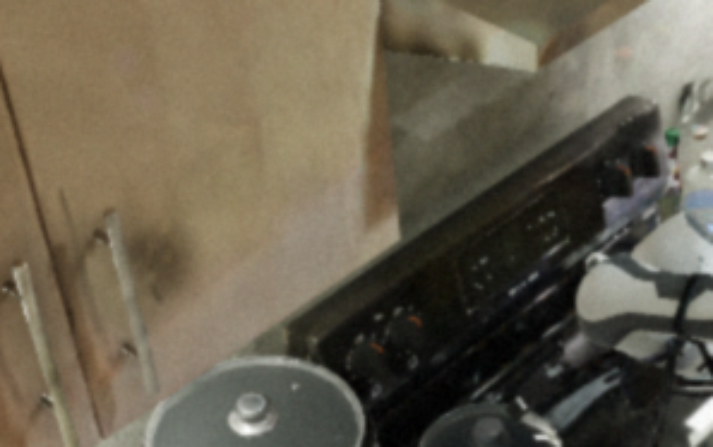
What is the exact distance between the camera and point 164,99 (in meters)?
1.220

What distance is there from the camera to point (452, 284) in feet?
6.395

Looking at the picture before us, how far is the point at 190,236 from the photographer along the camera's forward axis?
1303 mm

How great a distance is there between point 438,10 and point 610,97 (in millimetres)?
1000

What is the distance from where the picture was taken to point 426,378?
1999 mm

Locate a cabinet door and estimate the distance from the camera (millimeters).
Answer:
(174, 212), 1277 millimeters

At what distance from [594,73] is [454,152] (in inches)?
13.05

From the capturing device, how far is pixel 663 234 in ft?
5.010

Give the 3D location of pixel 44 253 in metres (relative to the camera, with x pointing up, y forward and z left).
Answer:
(-0.026, 1.187, 0.259)

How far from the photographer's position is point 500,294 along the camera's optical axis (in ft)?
6.625

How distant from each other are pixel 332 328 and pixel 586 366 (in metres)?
0.356

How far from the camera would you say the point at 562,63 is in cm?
216.0

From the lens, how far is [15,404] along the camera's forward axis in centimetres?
122.5

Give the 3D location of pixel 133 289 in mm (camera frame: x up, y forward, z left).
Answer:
(-57, 1223, 192)

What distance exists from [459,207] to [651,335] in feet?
2.024
